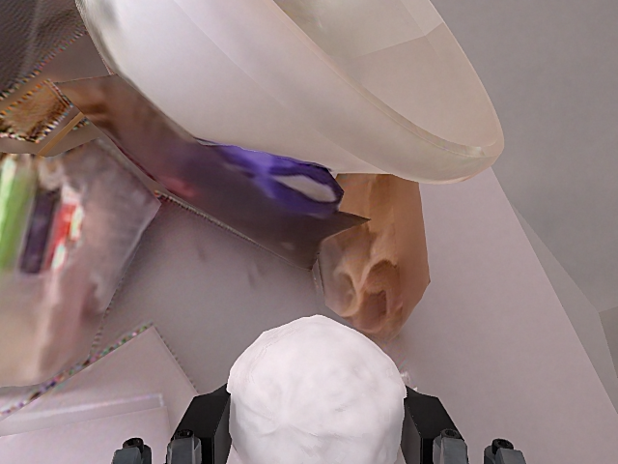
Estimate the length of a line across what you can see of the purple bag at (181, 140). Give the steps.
Physical size ≈ 21.2 cm
Edge pixels: (76, 78), (339, 233)
Size in pixels = sqrt((339 - 76)^2 + (233 - 78)^2) = 305 px
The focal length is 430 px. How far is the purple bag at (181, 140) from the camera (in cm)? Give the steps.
Distance from the camera = focal length * physical size / size in pixels = 430 * 21.2 / 305 = 29.9 cm
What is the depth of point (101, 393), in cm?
24.3
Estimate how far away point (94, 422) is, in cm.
22.7
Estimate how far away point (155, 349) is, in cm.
27.6
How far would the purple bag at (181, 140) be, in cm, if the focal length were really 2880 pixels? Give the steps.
Distance from the camera = focal length * physical size / size in pixels = 2880 * 21.2 / 305 = 200.2 cm
